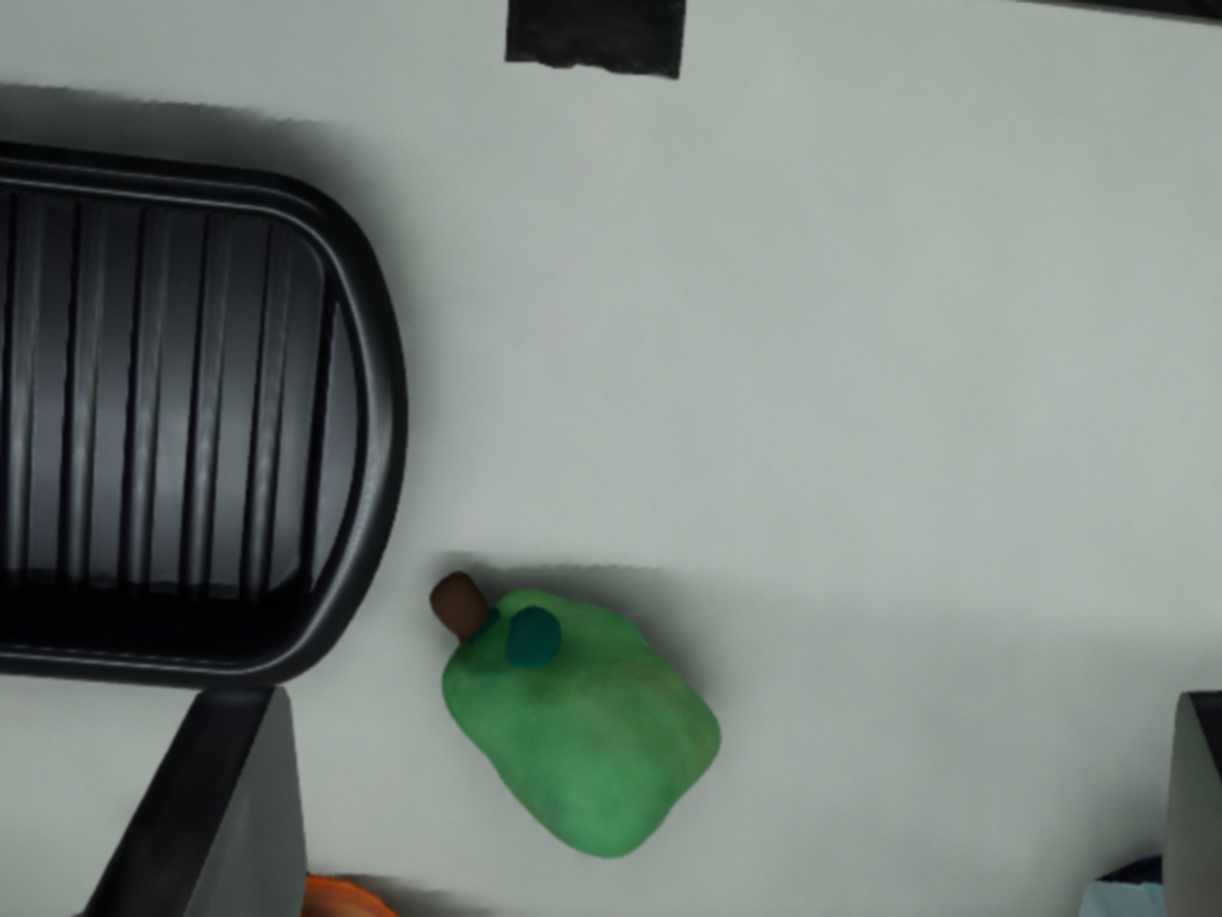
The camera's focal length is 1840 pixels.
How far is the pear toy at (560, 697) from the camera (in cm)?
54.0
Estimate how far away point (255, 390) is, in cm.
53.8
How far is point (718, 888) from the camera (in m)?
0.598
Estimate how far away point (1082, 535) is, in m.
0.579
